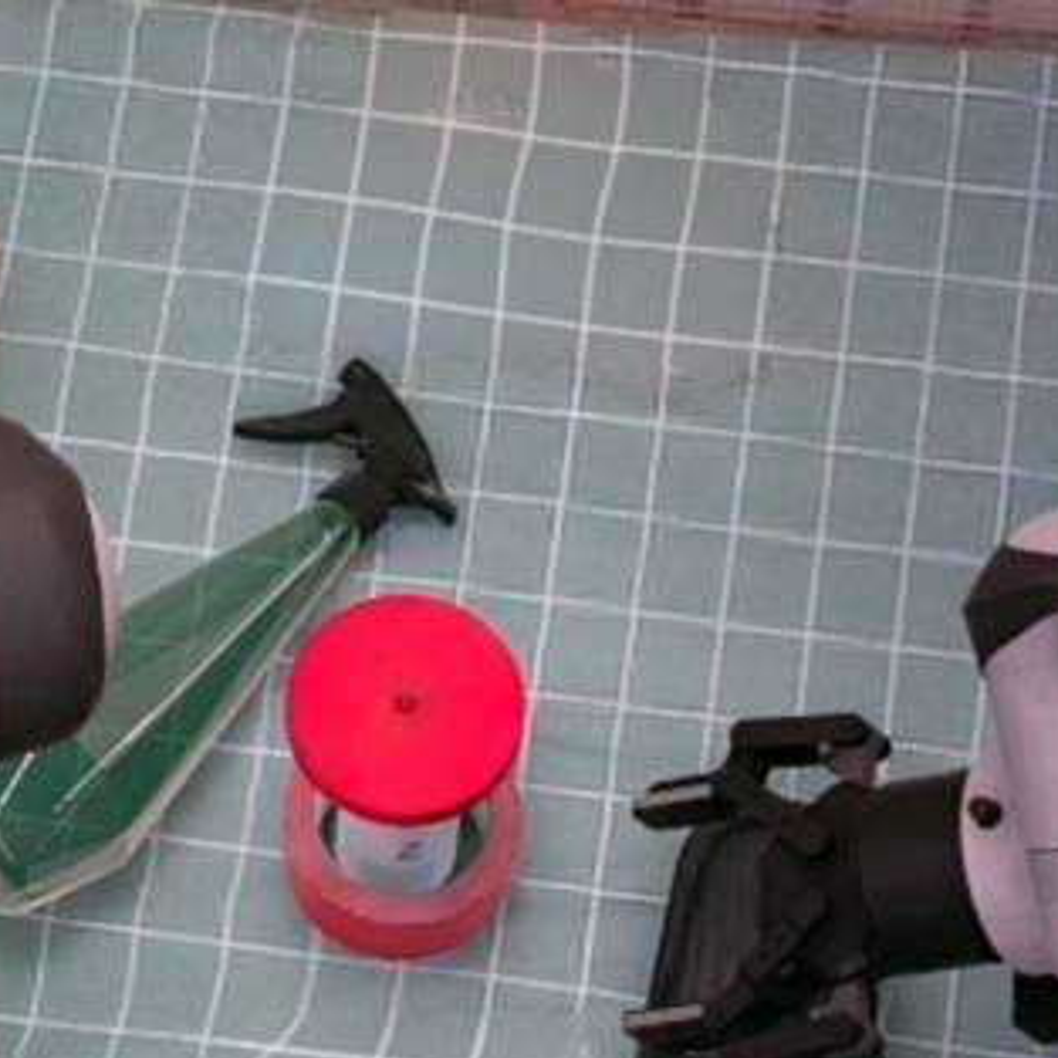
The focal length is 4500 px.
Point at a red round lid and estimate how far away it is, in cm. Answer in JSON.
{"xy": [424, 735], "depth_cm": 181.2}
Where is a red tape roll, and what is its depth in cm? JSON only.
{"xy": [356, 910], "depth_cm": 190.8}
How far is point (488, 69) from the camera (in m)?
2.11
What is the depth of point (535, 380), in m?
2.05
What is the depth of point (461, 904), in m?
1.91
